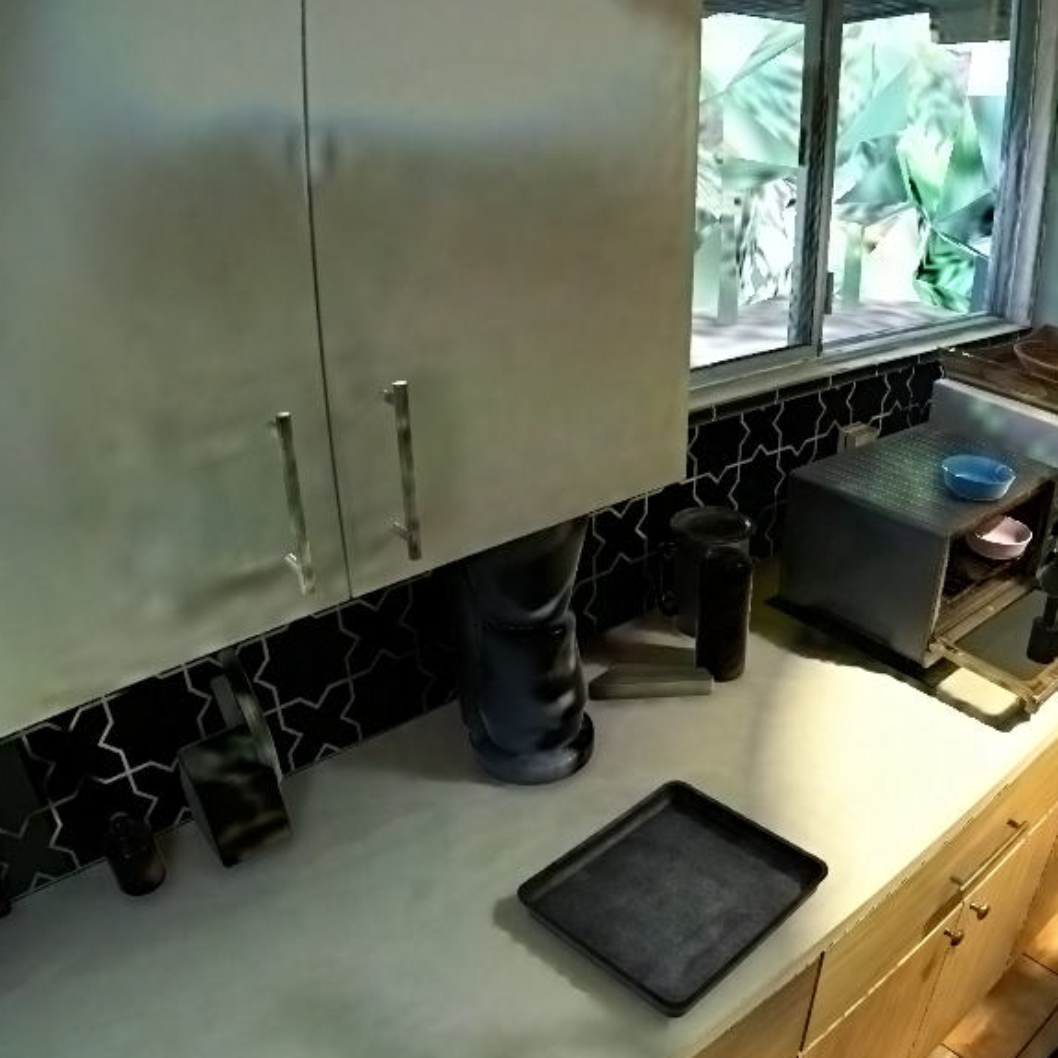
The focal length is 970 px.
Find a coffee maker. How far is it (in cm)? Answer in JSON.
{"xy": [534, 674], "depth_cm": 116.3}
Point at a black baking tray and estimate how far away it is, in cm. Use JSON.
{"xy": [630, 887], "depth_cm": 107.9}
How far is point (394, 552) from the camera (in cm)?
77.9
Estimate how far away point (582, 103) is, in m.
0.72
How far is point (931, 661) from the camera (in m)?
1.45
